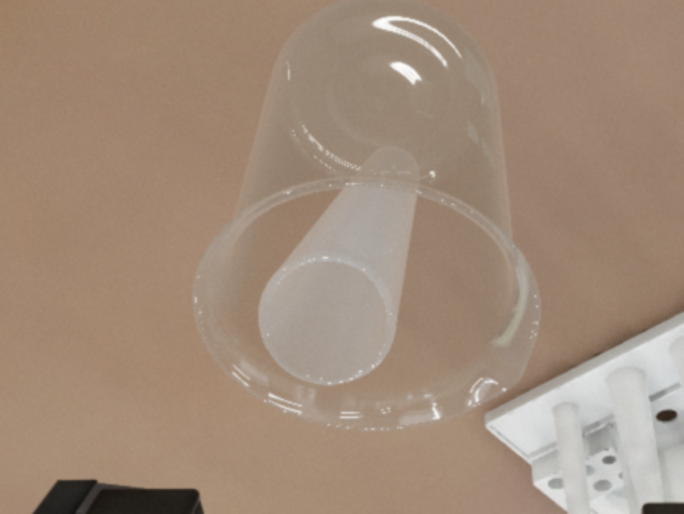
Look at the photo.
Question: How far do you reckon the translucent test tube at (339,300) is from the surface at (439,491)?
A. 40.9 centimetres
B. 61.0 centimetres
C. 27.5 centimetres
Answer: C

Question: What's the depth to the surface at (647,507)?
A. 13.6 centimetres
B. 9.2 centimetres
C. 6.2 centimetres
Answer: B

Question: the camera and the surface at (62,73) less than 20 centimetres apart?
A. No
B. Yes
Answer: A

